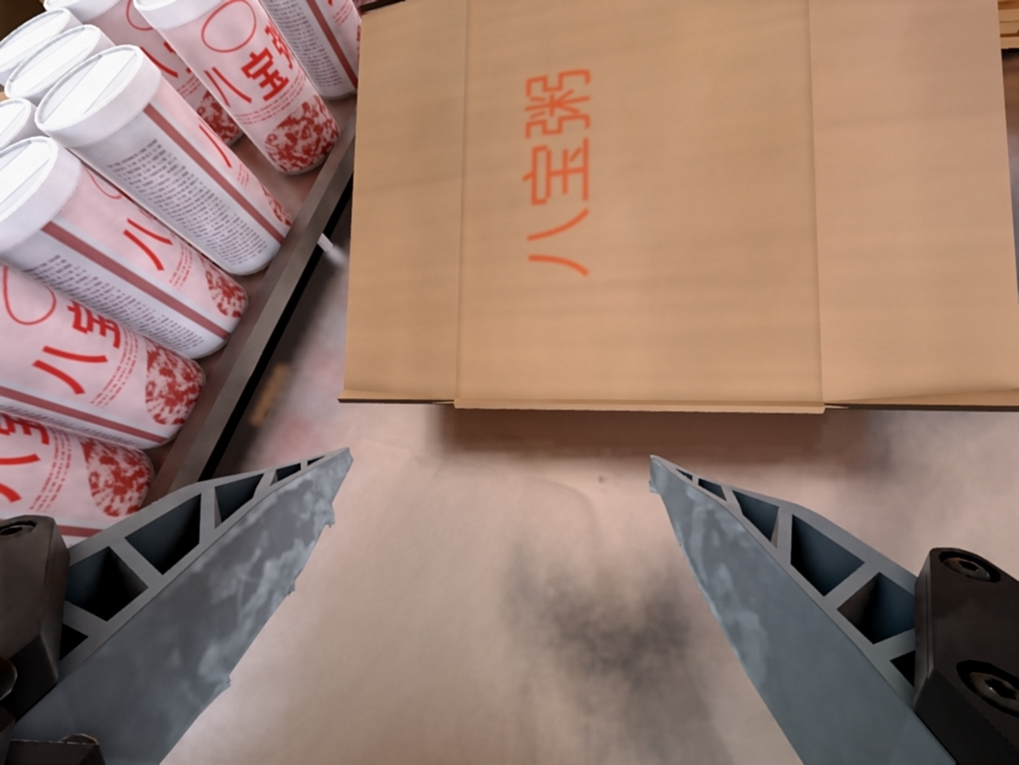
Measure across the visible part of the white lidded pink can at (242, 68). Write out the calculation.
Physical size ≈ 6.2 cm
Edges: (212, 95), (280, 35)
Size in pixels = √((280 − 212)² + (95 − 35)²) = 91 px
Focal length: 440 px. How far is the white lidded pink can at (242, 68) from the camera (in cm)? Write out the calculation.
Distance from the camera = focal length × physical size ÷ size in pixels = 440 × 6.2 ÷ 91 = 30.0 cm
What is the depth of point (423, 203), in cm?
21.0
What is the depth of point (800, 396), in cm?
16.0
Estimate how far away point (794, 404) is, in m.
0.159
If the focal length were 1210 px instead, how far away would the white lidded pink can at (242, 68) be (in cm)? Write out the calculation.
Distance from the camera = focal length × physical size ÷ size in pixels = 1210 × 6.2 ÷ 91 = 82.4 cm
